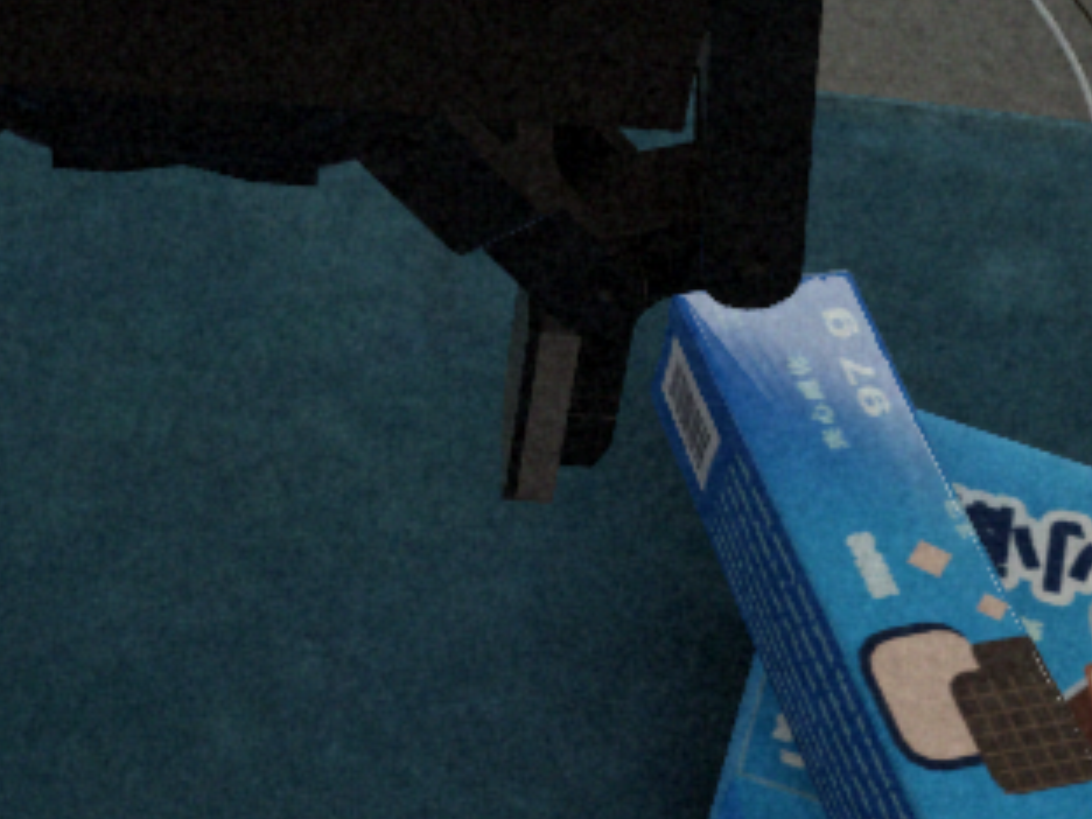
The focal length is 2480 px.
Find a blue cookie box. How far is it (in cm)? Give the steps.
Position in the image: (873, 519)
Edge pixels: (791, 730), (1025, 630)
Size in the image = √((1025 - 791)² + (730 - 630)²) = 254 px
Real size ≈ 6.3 cm
Distance from the camera = focal length · real size / size in the image = 2480 · 6.3 / 254 = 61.5 cm
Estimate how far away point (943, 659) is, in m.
0.597
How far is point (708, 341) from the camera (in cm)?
65.9
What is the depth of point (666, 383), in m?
0.686
